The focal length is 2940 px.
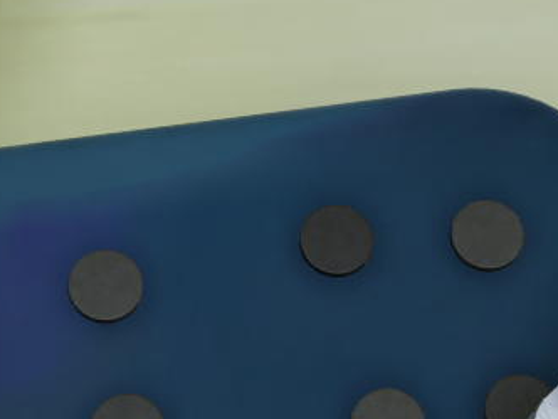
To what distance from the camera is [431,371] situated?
750 mm

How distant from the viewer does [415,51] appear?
0.864 meters

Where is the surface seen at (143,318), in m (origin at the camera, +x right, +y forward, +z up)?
(-0.034, 0.748, -0.028)

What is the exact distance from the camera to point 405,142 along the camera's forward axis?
77.2cm

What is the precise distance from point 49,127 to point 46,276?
0.104m

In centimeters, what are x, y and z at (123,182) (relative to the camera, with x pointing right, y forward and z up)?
(-4.0, 76.1, 0.7)

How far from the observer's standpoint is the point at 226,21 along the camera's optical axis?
0.862 metres

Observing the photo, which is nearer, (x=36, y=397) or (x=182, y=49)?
(x=36, y=397)

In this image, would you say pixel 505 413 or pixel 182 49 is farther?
pixel 182 49

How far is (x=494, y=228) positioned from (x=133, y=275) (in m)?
0.095

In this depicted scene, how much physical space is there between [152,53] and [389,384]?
0.156 meters

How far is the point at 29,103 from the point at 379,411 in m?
0.165

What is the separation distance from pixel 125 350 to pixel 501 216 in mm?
104

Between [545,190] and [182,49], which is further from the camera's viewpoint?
[182,49]

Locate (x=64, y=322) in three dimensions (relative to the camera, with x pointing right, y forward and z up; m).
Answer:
(-0.054, 0.746, -0.029)

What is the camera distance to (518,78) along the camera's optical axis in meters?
0.864

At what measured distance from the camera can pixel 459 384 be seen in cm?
74.9

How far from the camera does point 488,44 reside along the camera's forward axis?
34.14 inches

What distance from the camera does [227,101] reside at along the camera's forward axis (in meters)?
0.853

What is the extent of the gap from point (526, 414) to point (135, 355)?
3.95 inches

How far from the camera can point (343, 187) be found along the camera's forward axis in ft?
2.512
